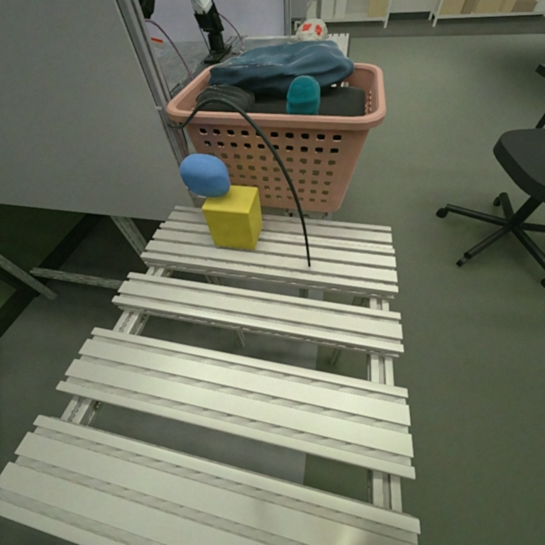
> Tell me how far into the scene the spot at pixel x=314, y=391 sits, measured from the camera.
0.321 meters
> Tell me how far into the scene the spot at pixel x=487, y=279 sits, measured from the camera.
1.266 meters
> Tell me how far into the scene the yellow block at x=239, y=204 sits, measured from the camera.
0.405 meters
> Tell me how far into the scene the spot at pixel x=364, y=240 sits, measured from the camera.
0.481 meters
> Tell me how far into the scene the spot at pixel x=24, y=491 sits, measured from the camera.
0.280 meters
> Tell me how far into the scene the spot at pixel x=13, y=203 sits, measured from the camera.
0.711 meters
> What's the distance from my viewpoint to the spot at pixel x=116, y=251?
1.532 meters
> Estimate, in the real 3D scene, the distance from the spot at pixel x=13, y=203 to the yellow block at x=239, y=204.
0.736 meters
